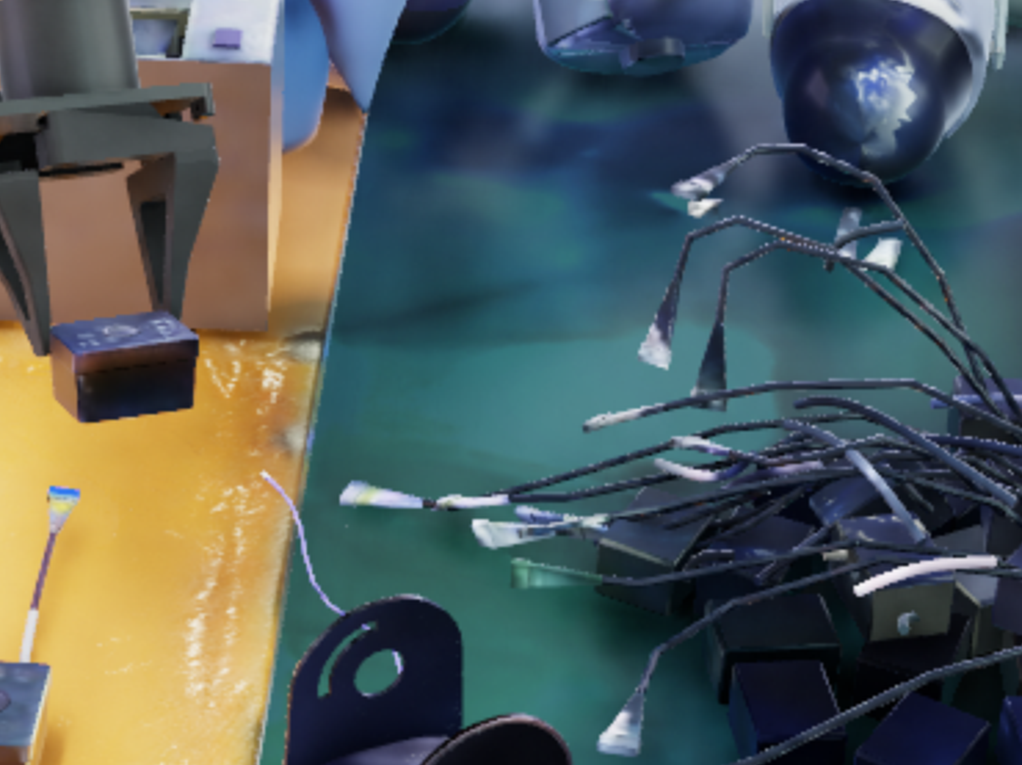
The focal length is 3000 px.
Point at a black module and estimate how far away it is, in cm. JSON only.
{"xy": [153, 354], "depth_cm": 119.8}
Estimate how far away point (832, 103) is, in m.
1.611
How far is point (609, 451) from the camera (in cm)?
142.4
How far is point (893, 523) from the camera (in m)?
1.276
